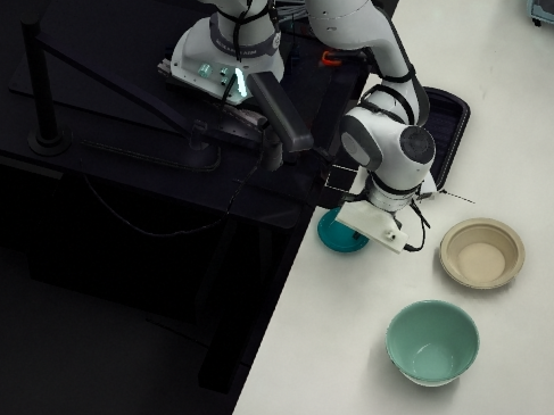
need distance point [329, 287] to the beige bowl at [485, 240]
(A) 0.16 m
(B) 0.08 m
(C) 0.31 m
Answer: (C)
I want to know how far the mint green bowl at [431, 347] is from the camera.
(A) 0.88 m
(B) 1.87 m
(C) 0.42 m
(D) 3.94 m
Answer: (D)
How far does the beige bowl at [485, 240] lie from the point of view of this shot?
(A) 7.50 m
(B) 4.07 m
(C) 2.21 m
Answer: (B)
